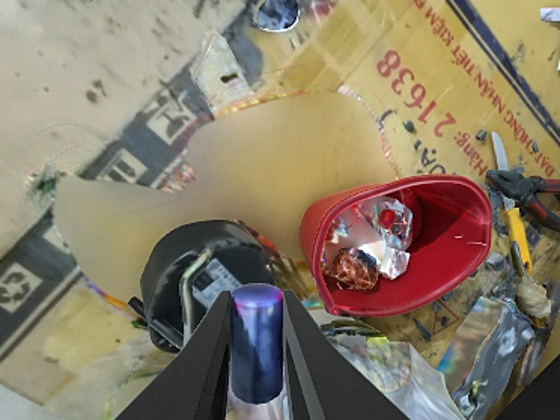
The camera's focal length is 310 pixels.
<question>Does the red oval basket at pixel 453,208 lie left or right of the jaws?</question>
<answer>right</answer>
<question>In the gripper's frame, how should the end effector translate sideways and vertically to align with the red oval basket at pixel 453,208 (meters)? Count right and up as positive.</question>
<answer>(0.22, -0.09)</answer>
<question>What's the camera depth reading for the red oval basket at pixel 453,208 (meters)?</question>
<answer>0.35</answer>
